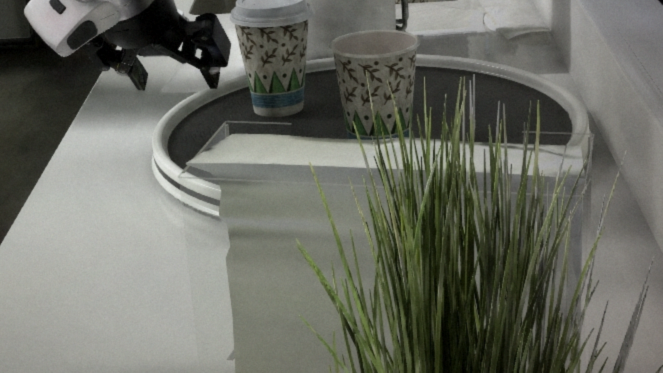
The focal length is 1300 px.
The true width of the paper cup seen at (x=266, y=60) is 0.07 m.
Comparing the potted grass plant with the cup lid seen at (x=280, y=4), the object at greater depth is the cup lid.
